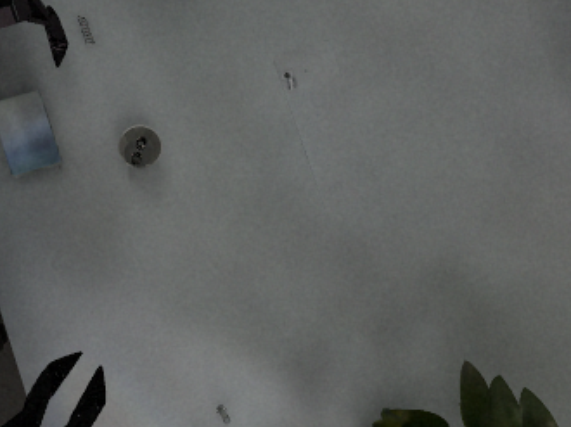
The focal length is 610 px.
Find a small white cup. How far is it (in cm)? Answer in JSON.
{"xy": [130, 140], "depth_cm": 103.0}
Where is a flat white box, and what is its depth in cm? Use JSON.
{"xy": [28, 125], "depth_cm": 98.0}
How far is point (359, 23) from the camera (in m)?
1.114
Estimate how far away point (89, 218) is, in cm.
101.2
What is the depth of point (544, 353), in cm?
109.9
